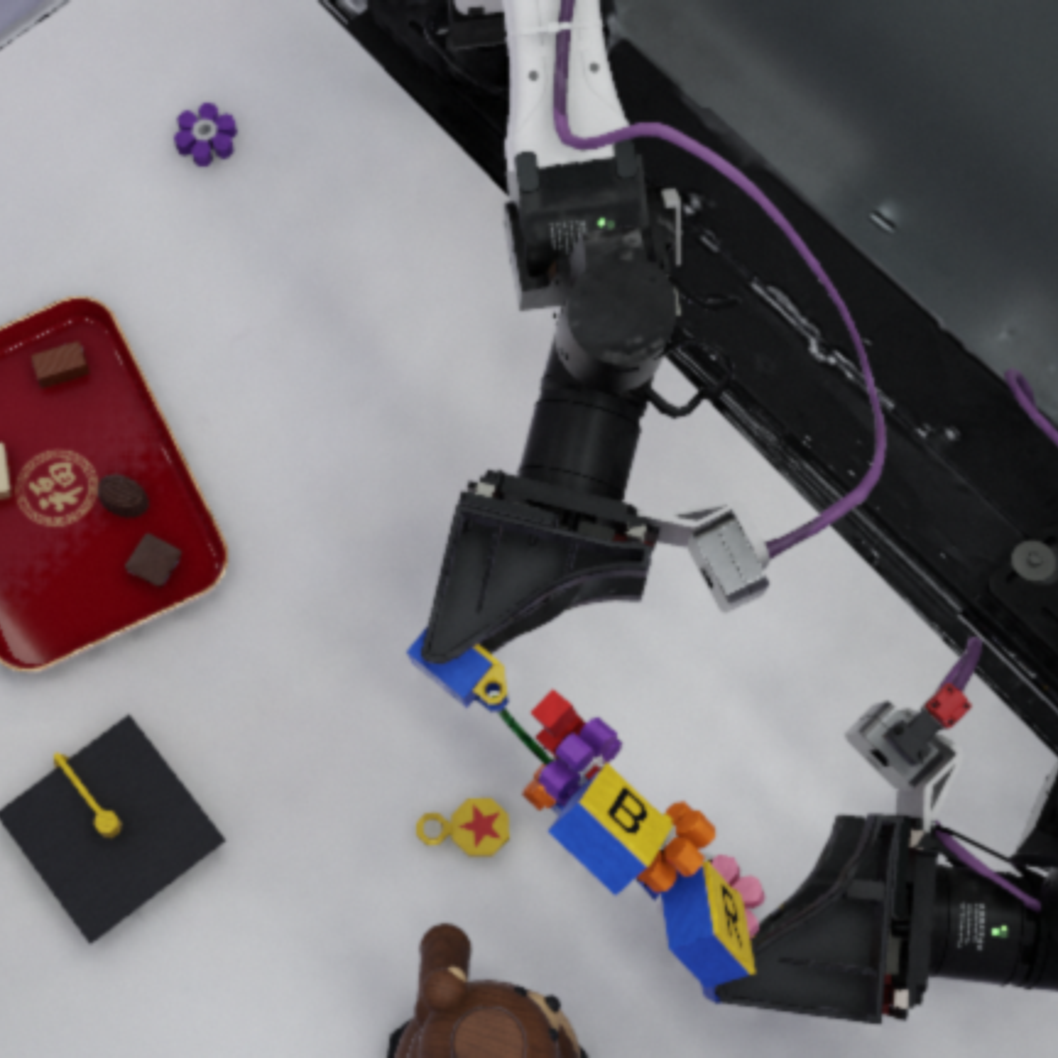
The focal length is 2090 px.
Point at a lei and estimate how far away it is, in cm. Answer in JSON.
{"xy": [628, 841], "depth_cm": 95.2}
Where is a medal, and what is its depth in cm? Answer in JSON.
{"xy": [476, 819], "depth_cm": 131.1}
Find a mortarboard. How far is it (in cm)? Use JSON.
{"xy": [128, 792], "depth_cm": 131.2}
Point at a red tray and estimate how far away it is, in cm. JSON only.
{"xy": [33, 566], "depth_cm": 138.7}
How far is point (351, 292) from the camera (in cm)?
145.6
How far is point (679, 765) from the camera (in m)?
1.328
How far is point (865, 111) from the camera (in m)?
1.490
